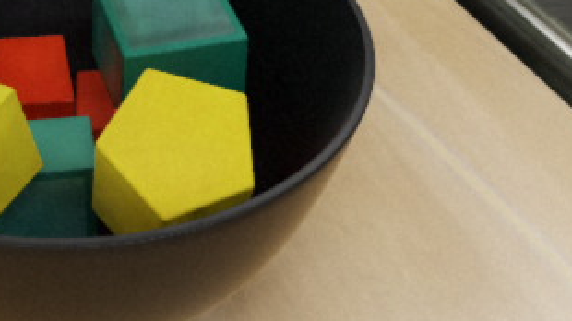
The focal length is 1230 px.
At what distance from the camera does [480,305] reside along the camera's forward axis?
367 millimetres

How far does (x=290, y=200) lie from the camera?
306 mm

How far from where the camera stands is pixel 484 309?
0.366 meters

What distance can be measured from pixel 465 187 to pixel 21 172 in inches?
6.03

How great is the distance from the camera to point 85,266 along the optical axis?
28.5 cm

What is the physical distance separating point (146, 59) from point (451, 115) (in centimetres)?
12.5

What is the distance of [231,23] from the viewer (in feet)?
1.218

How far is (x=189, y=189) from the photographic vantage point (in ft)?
0.979

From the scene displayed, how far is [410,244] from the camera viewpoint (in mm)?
383

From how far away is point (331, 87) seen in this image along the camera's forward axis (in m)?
0.368

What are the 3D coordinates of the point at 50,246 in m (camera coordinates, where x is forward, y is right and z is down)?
(0.278, -0.053, 0.019)

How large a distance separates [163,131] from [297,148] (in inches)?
3.31

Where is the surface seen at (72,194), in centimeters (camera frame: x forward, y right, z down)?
(34.1, -5.9, 0.9)

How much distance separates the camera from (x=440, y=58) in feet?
1.504

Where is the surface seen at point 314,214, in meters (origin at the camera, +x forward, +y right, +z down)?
(0.388, 0.009, 0.017)
